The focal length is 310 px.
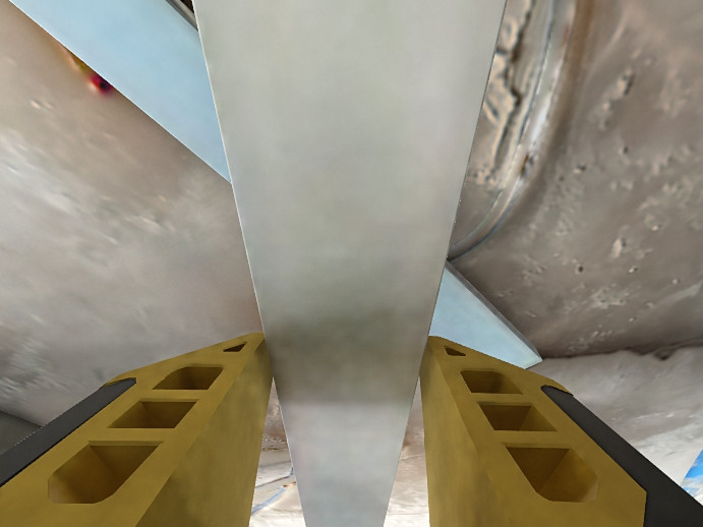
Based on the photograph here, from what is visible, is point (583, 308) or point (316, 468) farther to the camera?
point (583, 308)

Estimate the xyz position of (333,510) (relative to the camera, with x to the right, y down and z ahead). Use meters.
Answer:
(-0.008, 0.109, 0.136)

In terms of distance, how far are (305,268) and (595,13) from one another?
0.550 ft

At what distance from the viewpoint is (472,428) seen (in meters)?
0.051

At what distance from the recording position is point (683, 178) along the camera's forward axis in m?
0.164

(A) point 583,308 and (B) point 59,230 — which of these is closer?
(B) point 59,230

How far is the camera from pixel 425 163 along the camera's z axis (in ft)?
0.177

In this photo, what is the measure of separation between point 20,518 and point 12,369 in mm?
347

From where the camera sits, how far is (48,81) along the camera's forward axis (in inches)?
5.89

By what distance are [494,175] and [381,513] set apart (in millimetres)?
177

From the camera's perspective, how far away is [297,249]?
0.065m

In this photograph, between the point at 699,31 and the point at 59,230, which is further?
the point at 59,230

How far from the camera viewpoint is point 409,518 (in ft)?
1.548

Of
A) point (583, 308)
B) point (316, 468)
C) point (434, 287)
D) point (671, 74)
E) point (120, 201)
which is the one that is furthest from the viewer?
point (583, 308)

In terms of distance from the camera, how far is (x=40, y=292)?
22.3 cm

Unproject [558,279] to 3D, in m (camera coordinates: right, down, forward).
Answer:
(0.145, 0.011, 0.206)

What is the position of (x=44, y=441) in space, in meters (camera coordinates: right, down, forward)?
(-0.046, 0.027, 0.049)

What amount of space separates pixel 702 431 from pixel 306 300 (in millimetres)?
501

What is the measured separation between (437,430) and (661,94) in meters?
0.192

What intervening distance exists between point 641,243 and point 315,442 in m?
0.228

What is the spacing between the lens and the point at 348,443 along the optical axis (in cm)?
10.5

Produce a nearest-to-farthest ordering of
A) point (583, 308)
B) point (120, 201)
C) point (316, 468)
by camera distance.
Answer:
point (316, 468), point (120, 201), point (583, 308)

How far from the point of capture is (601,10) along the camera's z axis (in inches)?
4.92
